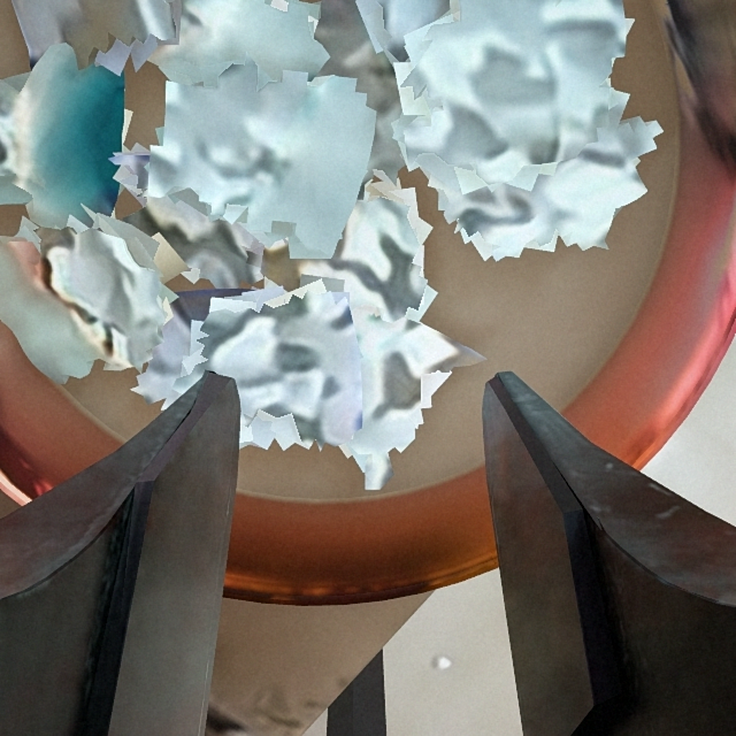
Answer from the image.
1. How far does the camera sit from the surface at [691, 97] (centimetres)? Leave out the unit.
29.3
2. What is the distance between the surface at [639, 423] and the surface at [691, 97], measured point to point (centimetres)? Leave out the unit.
11.7
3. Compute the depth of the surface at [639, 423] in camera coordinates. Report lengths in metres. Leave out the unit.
0.285
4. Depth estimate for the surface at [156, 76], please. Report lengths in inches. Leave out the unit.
12.0
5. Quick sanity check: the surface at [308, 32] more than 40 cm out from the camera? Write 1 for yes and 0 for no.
0
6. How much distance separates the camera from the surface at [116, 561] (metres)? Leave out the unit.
0.090
